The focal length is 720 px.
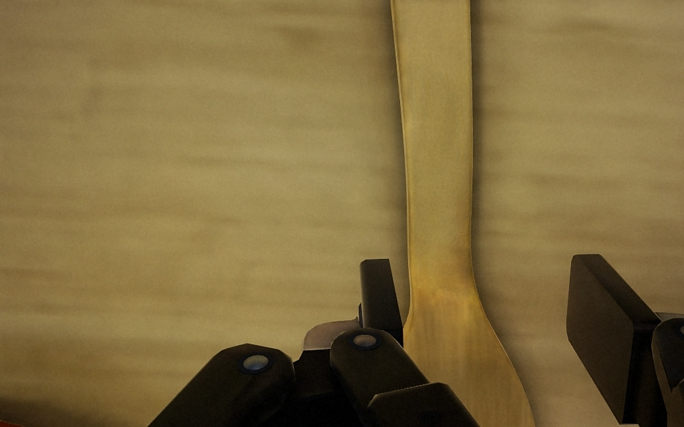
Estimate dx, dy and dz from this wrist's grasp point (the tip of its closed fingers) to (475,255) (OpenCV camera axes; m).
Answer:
(0.011, -0.005, 0.061)

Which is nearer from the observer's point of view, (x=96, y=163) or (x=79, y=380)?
(x=96, y=163)

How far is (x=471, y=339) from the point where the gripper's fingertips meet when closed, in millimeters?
62

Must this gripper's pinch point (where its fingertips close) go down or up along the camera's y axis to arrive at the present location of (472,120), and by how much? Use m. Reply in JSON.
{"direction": "up", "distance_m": 0.045}

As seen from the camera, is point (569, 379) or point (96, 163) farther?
point (569, 379)

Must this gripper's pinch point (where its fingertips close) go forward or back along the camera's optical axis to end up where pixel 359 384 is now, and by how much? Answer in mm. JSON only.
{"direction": "back", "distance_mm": 61}

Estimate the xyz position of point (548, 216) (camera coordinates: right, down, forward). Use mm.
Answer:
(65, 1, 226)

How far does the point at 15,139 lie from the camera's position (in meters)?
0.220

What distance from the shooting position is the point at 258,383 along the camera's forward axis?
111 millimetres

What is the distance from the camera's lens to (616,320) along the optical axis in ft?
0.452

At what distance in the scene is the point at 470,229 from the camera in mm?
219

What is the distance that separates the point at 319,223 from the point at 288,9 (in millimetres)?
66

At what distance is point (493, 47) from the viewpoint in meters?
0.210

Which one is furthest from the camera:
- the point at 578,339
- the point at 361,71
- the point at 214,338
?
the point at 214,338

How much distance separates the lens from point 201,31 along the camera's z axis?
209mm

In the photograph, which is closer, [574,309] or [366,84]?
[574,309]

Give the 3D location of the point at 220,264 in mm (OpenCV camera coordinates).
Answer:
(-39, 17, 232)

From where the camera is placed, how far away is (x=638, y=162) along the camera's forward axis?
0.221m

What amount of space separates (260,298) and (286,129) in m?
0.057

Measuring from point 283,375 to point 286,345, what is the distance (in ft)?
0.423

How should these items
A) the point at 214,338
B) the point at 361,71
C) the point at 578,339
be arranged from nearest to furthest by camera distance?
the point at 578,339 < the point at 361,71 < the point at 214,338

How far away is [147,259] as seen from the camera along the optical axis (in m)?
0.231

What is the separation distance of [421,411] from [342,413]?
27 mm

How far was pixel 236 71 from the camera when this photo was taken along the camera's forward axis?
213mm

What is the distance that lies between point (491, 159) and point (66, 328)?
5.90 inches

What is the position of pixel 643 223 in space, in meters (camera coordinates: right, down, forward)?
(0.096, 0.003, 0.227)

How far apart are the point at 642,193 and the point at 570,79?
0.044 meters
